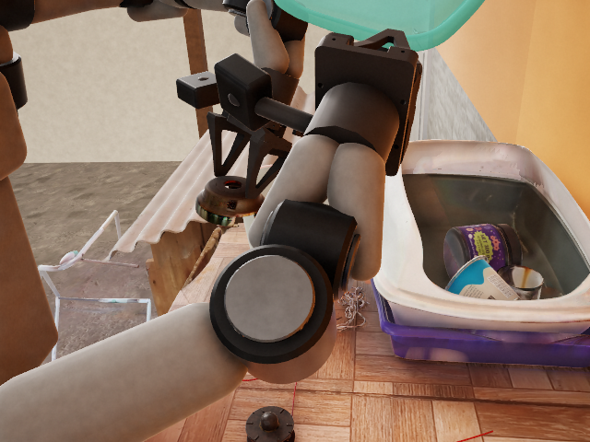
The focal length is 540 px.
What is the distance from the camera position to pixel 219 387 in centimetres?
27.2

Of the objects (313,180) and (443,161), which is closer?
(313,180)

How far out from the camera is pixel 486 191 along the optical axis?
1.019 meters

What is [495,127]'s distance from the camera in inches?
52.50

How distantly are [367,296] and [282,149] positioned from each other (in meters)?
0.362

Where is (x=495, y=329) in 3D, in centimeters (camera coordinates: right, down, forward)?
(25.3, 13.7, 67.8)

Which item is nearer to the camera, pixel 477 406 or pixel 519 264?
pixel 477 406

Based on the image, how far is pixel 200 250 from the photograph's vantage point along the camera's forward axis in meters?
1.552

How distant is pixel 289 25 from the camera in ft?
1.960

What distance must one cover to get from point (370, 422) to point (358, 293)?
0.267 metres

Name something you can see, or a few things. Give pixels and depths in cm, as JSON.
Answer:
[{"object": "purple tray", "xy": [471, 341], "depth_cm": 69.3}, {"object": "round dark cap", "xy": [225, 205], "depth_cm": 62.4}]

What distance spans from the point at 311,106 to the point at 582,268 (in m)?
1.370

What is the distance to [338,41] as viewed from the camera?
0.344m

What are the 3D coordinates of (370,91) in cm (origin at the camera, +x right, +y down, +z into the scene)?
(4.9, -8.4, 34.9)

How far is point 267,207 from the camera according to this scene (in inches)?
13.31

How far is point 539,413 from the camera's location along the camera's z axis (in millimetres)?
640

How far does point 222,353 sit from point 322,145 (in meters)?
0.138
